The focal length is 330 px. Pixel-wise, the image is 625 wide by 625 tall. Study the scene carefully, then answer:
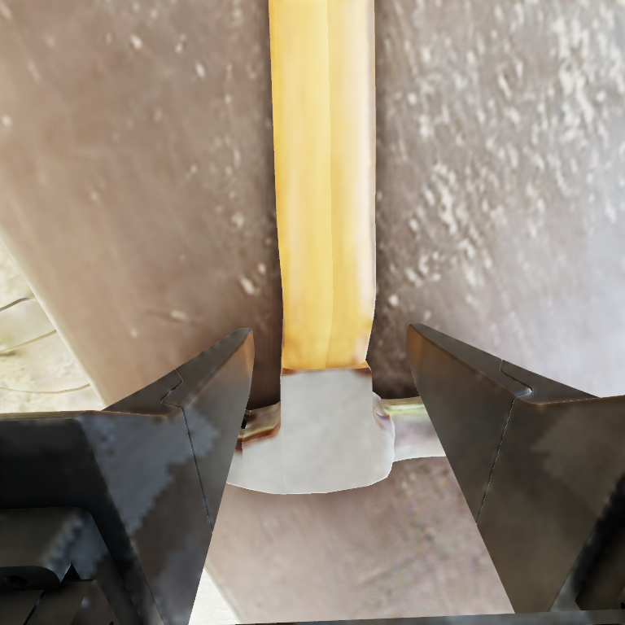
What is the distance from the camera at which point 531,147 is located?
12.1 centimetres

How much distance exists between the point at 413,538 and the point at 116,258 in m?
0.179

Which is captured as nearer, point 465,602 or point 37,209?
point 37,209

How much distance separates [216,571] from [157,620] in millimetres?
125

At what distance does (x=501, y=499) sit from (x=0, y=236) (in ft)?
0.572

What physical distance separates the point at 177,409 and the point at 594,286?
15.9 cm

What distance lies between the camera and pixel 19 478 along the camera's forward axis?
0.135 ft

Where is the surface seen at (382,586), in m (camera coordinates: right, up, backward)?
(0.035, -0.135, -0.163)

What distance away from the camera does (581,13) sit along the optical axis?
0.368ft

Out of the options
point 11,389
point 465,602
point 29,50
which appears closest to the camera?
point 29,50

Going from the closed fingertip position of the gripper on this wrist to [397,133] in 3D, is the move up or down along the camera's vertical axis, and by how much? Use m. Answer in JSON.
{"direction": "up", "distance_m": 0.073}

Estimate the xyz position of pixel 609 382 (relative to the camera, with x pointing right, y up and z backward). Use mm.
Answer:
(129, -30, -143)

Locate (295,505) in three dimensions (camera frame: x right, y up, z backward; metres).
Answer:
(-0.008, -0.088, -0.151)

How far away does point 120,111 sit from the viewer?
113 millimetres

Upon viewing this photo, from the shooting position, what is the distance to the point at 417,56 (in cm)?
11.3

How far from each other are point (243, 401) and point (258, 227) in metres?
0.064

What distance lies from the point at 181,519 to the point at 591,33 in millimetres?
188

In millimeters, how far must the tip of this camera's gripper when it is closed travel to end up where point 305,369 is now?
13

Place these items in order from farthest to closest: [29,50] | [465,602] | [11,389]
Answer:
[11,389] → [465,602] → [29,50]

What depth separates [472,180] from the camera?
0.123 m

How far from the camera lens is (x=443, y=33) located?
112 millimetres

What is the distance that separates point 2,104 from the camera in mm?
111

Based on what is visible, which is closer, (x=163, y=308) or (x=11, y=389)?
(x=163, y=308)

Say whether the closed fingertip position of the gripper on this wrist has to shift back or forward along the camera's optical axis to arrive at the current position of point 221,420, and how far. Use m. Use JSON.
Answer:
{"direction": "back", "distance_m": 0.033}

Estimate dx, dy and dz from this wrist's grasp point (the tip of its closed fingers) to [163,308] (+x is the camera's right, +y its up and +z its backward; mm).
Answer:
(-64, 11, -15)

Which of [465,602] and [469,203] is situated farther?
[465,602]

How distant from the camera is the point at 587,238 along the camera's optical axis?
0.129m
